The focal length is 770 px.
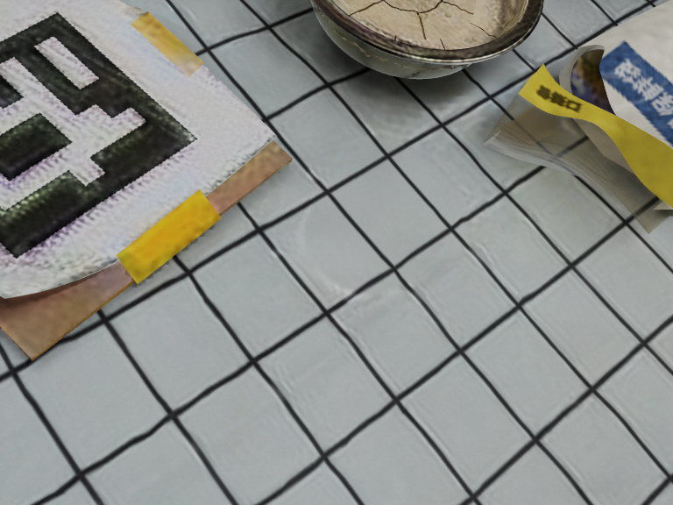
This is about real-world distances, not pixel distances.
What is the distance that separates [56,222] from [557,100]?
23.2 centimetres

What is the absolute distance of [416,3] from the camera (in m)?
0.388

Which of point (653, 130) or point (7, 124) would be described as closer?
point (7, 124)

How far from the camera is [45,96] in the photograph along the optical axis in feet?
1.117

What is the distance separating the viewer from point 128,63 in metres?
0.359

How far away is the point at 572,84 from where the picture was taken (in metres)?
0.408

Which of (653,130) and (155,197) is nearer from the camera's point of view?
(155,197)

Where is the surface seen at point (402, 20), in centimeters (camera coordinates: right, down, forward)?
(3.3, -11.5, 38.2)

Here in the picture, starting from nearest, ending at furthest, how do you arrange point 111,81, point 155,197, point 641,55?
point 155,197
point 111,81
point 641,55

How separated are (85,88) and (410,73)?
0.153 meters

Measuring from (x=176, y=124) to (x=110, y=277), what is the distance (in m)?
0.081

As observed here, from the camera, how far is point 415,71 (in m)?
0.376

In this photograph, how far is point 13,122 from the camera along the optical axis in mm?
331

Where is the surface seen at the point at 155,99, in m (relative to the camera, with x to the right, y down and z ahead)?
(-0.083, -0.070, 0.352)

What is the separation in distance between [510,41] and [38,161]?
0.221 metres

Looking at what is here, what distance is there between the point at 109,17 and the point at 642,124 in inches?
10.21

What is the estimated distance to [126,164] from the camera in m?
0.333

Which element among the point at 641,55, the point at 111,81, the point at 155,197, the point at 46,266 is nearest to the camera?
the point at 46,266

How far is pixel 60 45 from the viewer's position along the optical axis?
35.5cm

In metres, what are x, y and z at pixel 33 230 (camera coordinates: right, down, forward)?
(-0.122, -0.009, 0.310)

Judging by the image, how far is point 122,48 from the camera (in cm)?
36.2

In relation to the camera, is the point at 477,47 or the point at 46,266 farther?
the point at 477,47
